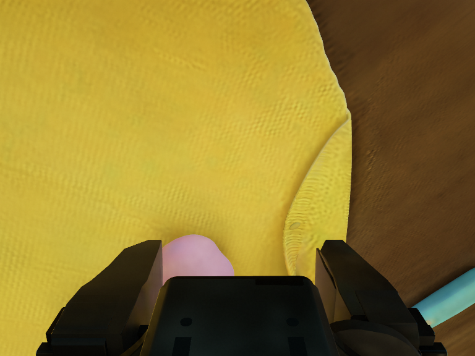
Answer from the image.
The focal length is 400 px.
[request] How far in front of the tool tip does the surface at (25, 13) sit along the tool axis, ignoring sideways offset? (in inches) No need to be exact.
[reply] 2
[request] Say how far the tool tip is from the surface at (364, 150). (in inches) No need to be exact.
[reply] 4
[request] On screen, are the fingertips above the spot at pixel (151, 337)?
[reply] yes
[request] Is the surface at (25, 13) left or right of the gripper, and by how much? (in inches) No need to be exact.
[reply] 3 to the left
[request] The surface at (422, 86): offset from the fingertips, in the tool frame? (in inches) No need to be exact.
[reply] 3 to the right; 2 up; 3 forward
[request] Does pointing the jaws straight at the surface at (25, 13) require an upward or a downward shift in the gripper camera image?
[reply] up
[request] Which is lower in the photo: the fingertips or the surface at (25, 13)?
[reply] the fingertips
